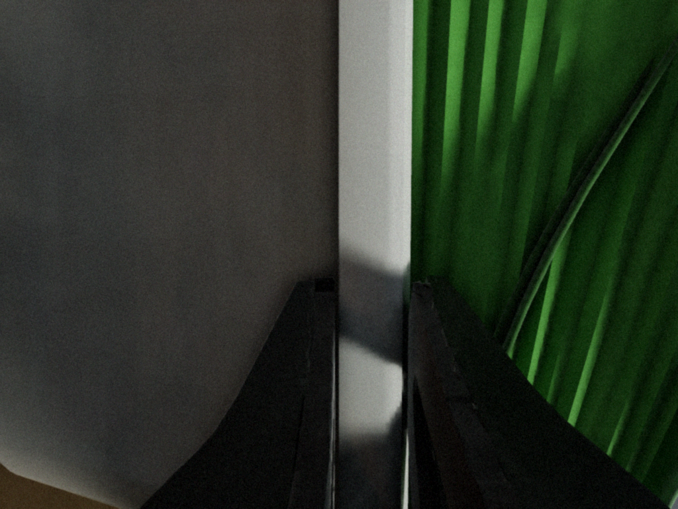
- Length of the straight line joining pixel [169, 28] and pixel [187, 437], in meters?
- Best guess: 0.065 meters.
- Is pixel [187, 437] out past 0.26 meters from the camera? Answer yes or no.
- No
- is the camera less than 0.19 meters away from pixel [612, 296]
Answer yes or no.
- Yes
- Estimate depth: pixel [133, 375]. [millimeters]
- I'd estimate 118 millimeters.
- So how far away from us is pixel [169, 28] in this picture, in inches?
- 4.3 inches, roughly.
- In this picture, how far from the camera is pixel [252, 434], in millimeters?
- Approximately 62 millimeters.
